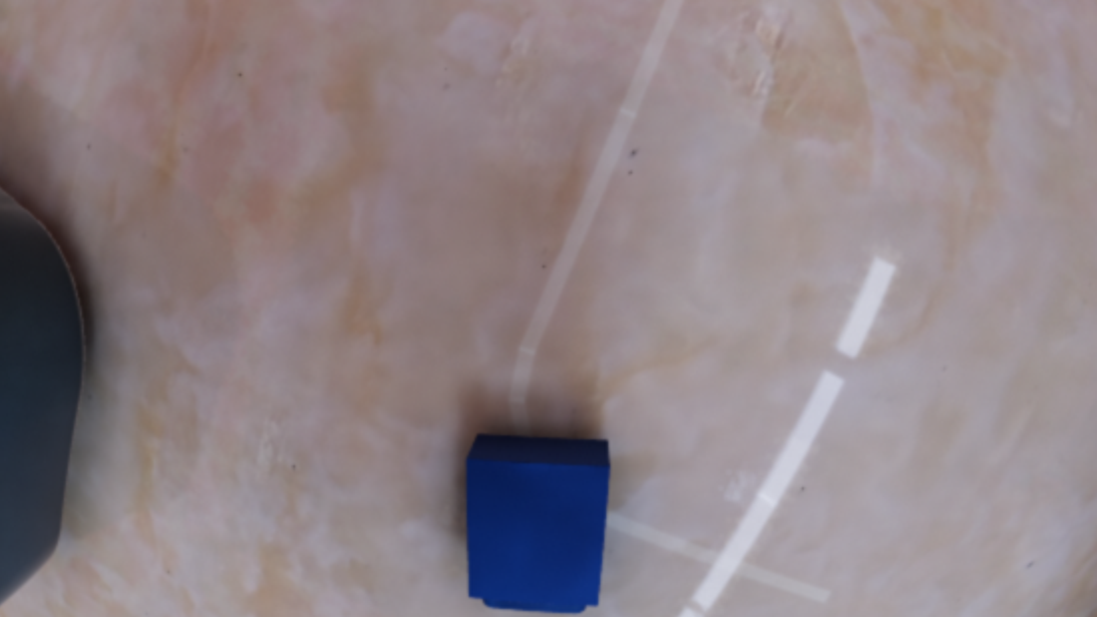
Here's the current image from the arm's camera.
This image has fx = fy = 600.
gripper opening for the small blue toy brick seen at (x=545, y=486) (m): 0.032
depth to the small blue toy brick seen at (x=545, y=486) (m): 0.129
